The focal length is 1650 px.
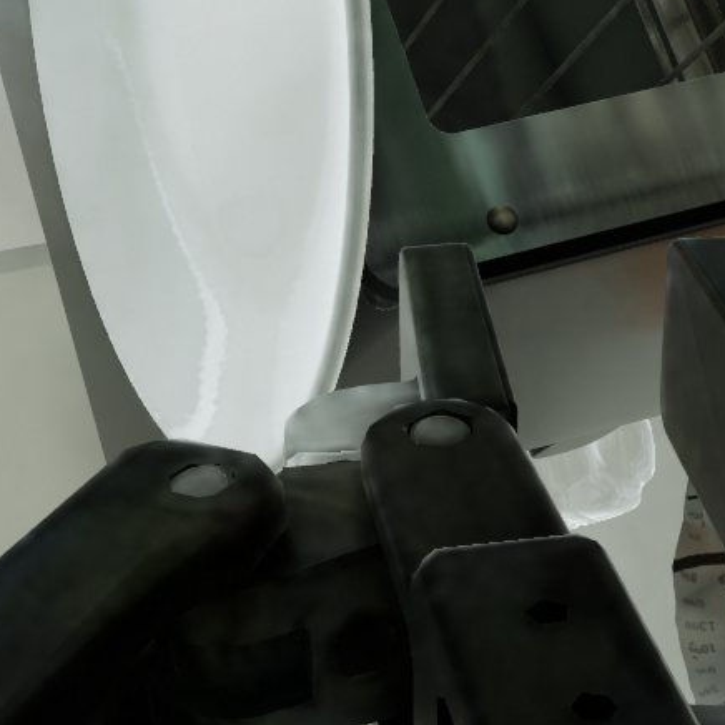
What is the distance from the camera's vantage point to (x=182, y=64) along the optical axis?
0.32 m

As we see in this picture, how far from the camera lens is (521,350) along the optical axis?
0.35 m

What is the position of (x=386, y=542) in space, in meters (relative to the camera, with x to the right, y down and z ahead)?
(0.002, 0.013, 0.117)

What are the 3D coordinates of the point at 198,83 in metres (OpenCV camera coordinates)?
(-0.032, -0.054, 0.315)

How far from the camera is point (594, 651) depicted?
94 mm

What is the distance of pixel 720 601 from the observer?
0.42m

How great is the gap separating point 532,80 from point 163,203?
0.752 ft

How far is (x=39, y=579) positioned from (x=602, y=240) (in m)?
0.20

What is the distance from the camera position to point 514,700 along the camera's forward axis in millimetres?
90

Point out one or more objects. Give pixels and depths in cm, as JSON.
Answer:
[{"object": "white plate", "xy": [241, 5], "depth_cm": 28.6}]

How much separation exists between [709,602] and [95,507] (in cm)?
32.3

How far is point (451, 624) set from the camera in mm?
97

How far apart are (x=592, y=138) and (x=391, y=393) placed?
0.556 feet

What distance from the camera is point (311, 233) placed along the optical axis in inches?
10.88

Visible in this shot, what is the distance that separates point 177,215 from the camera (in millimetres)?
340
